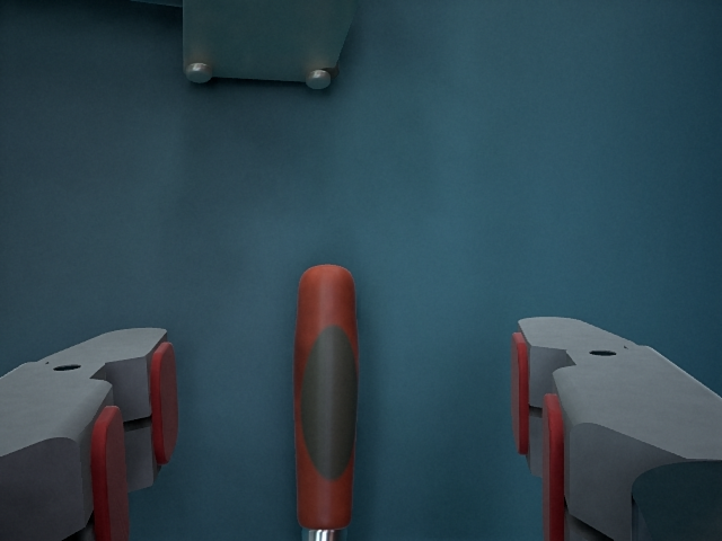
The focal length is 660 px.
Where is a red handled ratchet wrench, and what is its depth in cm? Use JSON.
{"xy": [327, 304], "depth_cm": 23.9}
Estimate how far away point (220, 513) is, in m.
0.23
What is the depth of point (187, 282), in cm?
25.5
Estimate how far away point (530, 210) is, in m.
0.30
